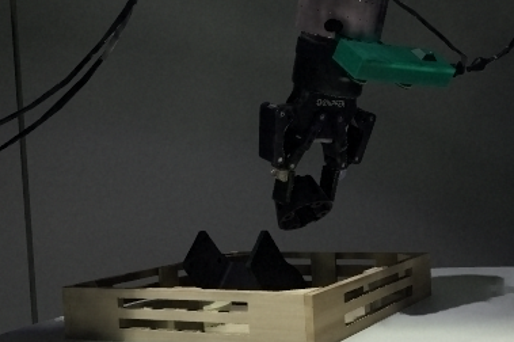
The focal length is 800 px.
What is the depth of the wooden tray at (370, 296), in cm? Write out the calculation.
Real span ≈ 36.2 cm
Edge pixels: (62, 302), (416, 302)
Apparent span = 416 − 62 = 354 px
Depth = focal length × real span / apparent span = 800 × 36.2 / 354 = 81.8 cm
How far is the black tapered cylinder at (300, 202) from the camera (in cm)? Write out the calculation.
Real span ≈ 5.9 cm
Edge pixels: (276, 221), (321, 187)
Apparent span = √((321 − 276)² + (221 − 187)²) = 56 px
Depth = focal length × real span / apparent span = 800 × 5.9 / 56 = 84.3 cm
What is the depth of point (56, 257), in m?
1.333
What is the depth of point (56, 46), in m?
1.316
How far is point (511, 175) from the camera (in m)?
1.634
